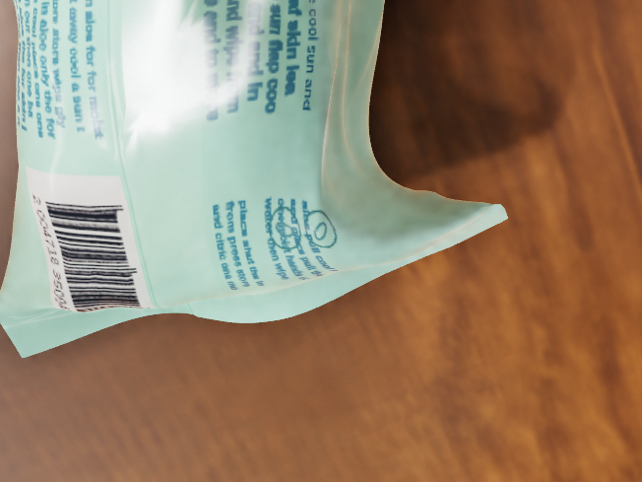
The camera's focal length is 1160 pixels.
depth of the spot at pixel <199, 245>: 165 mm
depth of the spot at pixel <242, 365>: 224 mm
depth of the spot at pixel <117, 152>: 156 mm
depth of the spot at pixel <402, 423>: 233 mm
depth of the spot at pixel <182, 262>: 167 mm
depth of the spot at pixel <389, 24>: 193 mm
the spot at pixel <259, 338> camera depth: 222 mm
